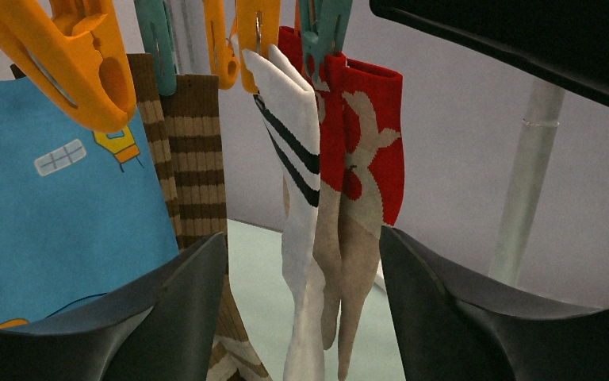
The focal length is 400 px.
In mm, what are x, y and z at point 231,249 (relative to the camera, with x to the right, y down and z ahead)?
(-113, 92, 631)

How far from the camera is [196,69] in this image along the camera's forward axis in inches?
26.25

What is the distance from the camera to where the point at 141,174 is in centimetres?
20.3

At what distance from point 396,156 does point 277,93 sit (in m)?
0.082

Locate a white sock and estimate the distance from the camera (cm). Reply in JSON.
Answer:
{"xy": [301, 272], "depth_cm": 17.2}

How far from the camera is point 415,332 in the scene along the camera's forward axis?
0.355 feet

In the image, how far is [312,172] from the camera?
14.9 cm

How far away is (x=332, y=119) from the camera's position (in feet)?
0.747

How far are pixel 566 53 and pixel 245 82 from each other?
0.118 m

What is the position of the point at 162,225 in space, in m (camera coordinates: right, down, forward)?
(-0.075, 0.018, 0.212)

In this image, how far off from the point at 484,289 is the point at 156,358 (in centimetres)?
7.2

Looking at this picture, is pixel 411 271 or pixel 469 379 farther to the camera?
pixel 411 271

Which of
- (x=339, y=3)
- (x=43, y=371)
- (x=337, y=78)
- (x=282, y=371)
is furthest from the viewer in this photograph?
(x=282, y=371)

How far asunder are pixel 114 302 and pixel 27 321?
0.126 meters

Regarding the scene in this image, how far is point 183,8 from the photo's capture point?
2.069 feet

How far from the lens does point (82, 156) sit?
0.597 feet

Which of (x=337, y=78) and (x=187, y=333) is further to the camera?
(x=337, y=78)

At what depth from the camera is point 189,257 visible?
0.114m
